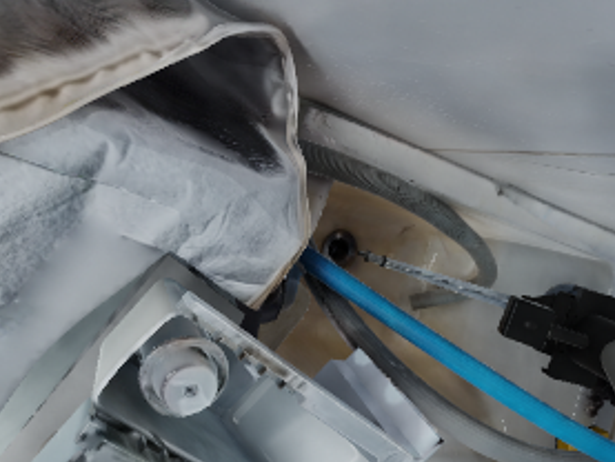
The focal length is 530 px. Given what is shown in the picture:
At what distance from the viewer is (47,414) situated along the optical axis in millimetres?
265

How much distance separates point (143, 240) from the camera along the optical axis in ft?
0.741

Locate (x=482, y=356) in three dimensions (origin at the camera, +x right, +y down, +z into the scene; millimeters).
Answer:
(263, 186, 847)

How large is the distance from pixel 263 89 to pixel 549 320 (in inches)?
15.41

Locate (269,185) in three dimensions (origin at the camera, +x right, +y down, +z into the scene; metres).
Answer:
(-0.019, -0.023, 0.254)

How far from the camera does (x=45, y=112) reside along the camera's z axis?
0.189 m

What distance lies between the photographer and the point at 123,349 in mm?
202

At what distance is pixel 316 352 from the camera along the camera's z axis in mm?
794

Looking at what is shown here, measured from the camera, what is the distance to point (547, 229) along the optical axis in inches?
25.19

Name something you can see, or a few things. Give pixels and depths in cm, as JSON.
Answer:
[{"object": "blue water hose", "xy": [569, 434], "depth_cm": 31.6}, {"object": "detergent drawer", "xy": [300, 454], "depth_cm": 26.0}, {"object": "grey ribbed drain hose", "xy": [340, 169], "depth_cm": 46.2}]

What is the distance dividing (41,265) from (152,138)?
0.068m

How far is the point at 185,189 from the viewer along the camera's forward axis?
0.224 metres

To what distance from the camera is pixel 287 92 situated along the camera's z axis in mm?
332
